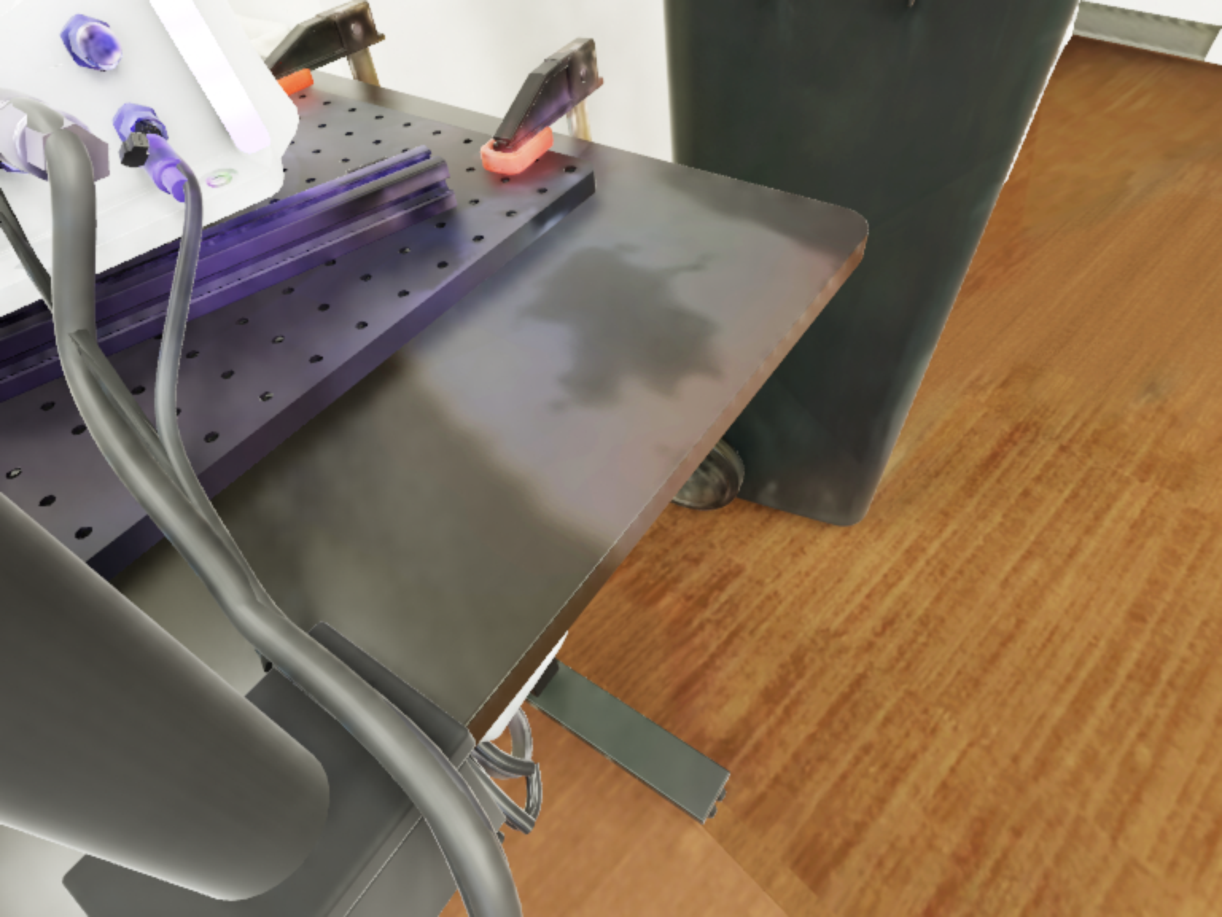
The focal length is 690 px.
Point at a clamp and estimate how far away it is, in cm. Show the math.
Position in the image: (326, 27)
Edges: (270, 53), (383, 41)
Span in pixels = √((383 - 270)² + (53 - 41)²) = 114 px
Physical span ≈ 8.4 cm
Depth = focal length × physical span / span in pixels = 690 × 8.4 / 114 = 50.8 cm
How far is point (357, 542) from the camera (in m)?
0.241
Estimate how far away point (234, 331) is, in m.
0.304
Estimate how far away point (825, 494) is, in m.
1.137
